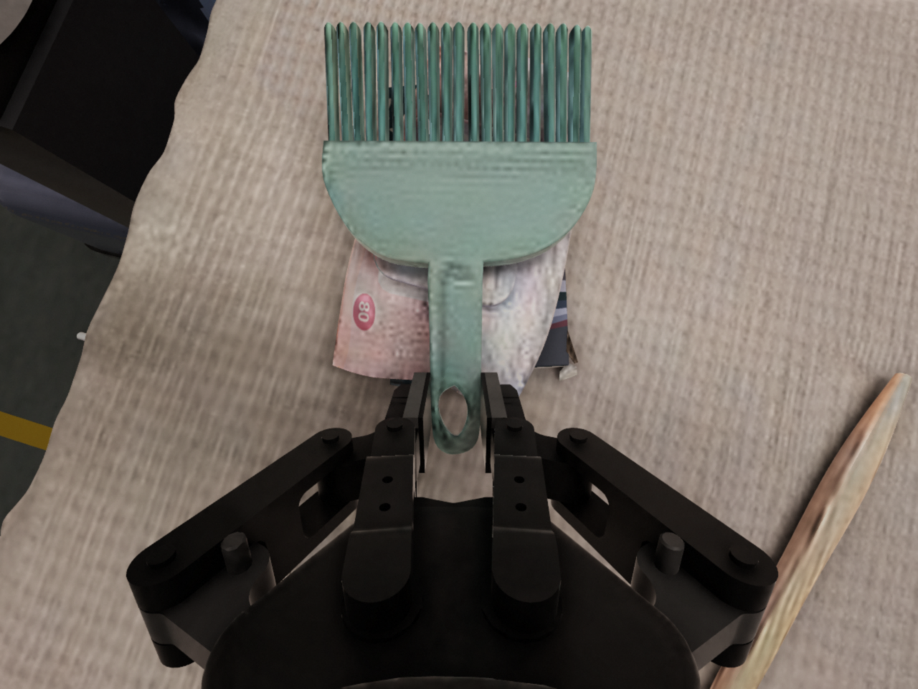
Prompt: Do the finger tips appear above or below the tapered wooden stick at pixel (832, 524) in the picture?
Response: above

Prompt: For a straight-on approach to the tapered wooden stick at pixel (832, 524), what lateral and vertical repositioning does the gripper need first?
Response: 0.182 m to the right, 0.073 m down

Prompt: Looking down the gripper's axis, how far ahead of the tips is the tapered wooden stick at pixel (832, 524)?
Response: 0.010 m

